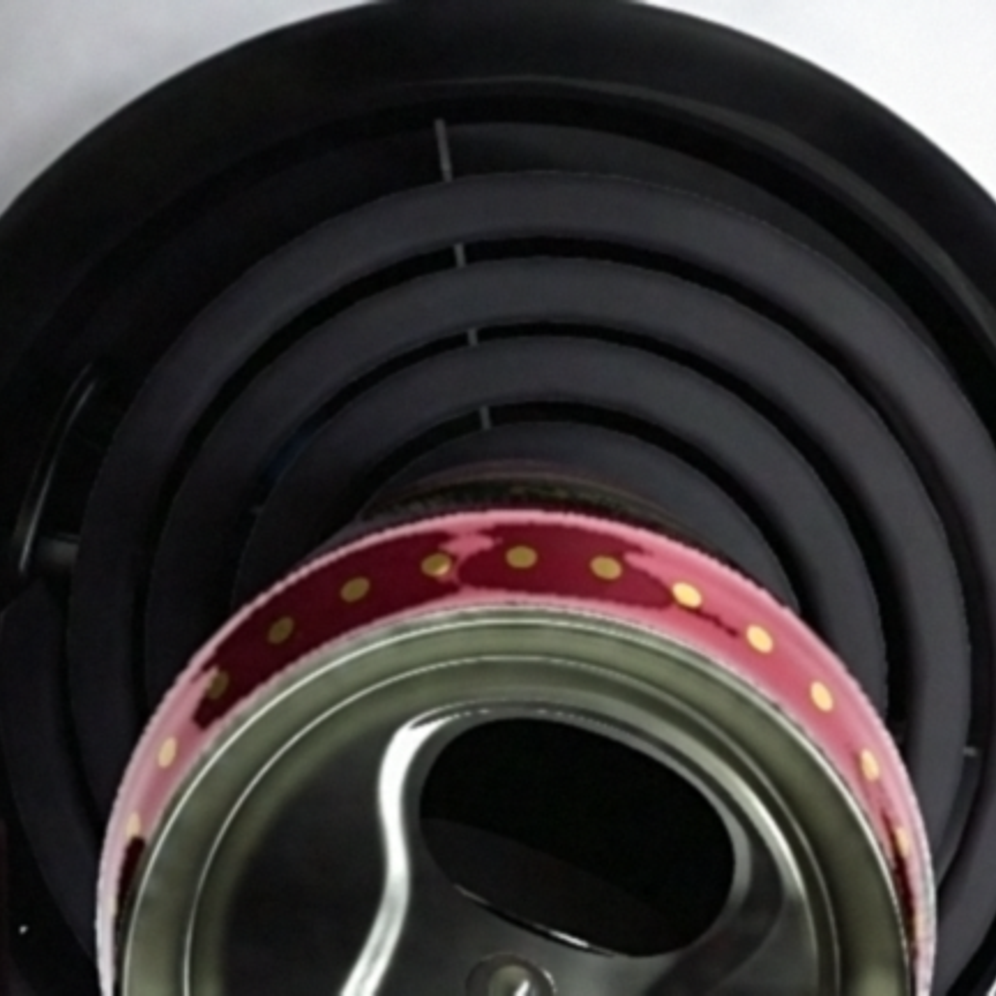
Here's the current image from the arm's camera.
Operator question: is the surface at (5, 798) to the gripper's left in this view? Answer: Yes
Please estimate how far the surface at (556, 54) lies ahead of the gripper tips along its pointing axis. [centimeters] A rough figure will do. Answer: Roughly 9 centimeters
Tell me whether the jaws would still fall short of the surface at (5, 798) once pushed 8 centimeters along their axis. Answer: Yes
